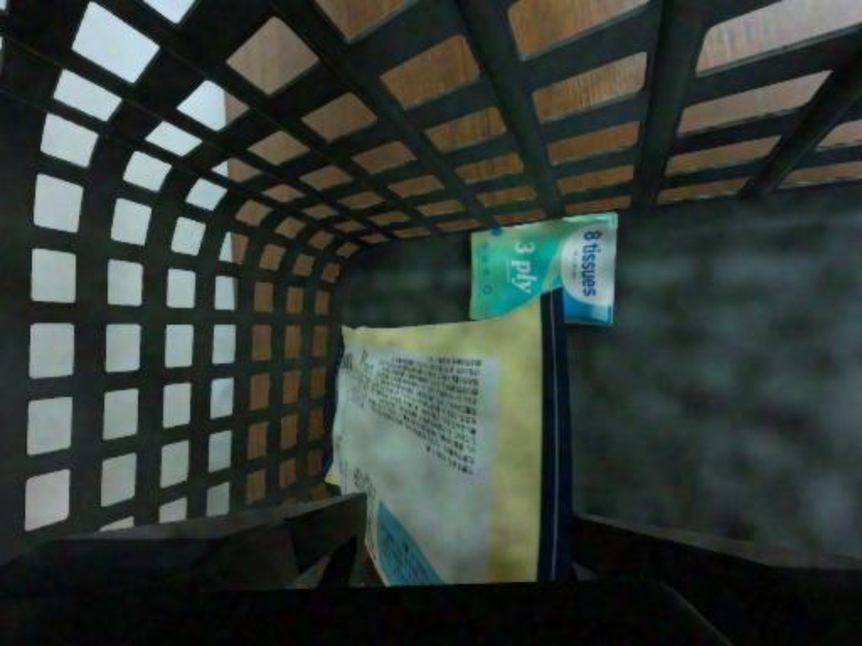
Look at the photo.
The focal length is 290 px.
Still short of the grey plastic basket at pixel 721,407 after the jaws advance 1 cm straight ahead? True or false?

True.

Along the gripper's forward direction, how far do the fingertips have left to the spot at pixel 805,293 (cm)?

1.2

How far apart sideways are the gripper tips and the spot at pixel 805,293, and in what direction (cm)? Positive means right.

+14.8

